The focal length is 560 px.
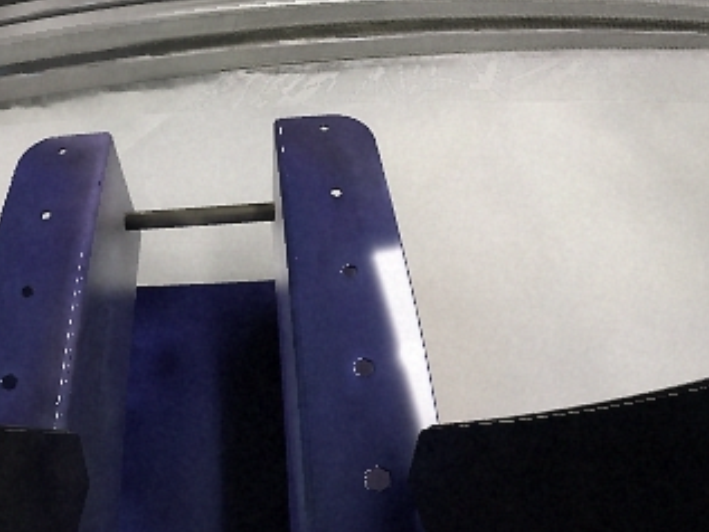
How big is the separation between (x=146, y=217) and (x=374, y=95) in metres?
0.16

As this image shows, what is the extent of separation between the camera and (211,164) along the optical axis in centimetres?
23.6

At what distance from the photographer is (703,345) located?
0.21m

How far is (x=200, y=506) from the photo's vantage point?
15.8 cm

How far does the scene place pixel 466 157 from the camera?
25.4cm

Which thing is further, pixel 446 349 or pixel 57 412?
pixel 446 349

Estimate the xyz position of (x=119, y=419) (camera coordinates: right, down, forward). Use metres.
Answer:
(-0.058, 0.041, 0.131)

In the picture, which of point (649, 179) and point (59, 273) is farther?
point (649, 179)

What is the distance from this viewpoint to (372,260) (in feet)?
0.39

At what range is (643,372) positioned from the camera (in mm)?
201

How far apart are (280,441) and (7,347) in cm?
9.7

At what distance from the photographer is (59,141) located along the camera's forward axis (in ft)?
0.42

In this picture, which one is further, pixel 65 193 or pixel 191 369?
pixel 191 369

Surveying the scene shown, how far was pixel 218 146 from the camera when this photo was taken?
0.24 meters

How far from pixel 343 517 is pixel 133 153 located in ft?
0.66

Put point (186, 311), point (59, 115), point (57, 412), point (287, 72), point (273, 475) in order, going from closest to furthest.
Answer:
1. point (57, 412)
2. point (273, 475)
3. point (186, 311)
4. point (59, 115)
5. point (287, 72)

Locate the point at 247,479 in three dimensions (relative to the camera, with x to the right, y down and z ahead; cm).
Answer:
(-3.1, 6.7, 16.5)

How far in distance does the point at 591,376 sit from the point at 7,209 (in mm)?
199

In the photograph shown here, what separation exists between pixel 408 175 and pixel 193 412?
135 millimetres

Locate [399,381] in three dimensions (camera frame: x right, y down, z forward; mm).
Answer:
(9, 21, 104)

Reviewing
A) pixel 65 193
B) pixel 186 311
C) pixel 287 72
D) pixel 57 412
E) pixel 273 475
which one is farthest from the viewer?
pixel 287 72

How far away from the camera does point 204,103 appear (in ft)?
0.85

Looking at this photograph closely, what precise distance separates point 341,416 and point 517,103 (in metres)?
0.23
